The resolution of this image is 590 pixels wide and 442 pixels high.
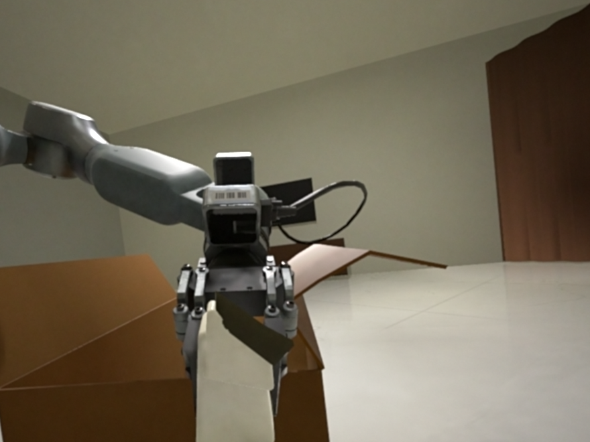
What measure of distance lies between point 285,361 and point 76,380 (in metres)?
0.51

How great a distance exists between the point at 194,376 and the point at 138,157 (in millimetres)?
372

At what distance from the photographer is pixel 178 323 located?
0.602 ft

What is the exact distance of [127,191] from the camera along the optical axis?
39.7 cm

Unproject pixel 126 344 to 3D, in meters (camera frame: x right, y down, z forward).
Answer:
(-0.388, 0.281, 0.617)

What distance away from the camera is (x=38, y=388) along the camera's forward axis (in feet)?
1.02

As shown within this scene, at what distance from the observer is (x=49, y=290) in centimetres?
49.9

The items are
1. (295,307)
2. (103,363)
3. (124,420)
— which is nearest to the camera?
(295,307)

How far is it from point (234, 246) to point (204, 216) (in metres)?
0.05

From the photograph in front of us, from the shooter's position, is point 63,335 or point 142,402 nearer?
point 142,402

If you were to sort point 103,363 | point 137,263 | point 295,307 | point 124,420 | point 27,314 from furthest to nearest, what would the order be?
point 137,263, point 103,363, point 27,314, point 124,420, point 295,307

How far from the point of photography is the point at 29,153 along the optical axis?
1.392ft

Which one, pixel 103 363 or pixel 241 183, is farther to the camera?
pixel 103 363

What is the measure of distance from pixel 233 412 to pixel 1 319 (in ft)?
1.63

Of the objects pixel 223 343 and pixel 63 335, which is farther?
pixel 63 335

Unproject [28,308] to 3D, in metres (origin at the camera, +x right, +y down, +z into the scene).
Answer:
(-0.451, 0.144, 0.434)

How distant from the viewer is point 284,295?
0.21m

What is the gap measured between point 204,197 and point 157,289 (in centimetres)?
79.9

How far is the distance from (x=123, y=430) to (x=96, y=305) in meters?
0.36

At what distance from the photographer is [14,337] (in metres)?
0.38

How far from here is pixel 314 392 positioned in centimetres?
32.4

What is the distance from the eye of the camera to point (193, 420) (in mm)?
317

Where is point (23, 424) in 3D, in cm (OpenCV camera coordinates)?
(-34.4, 25.7, 30.8)
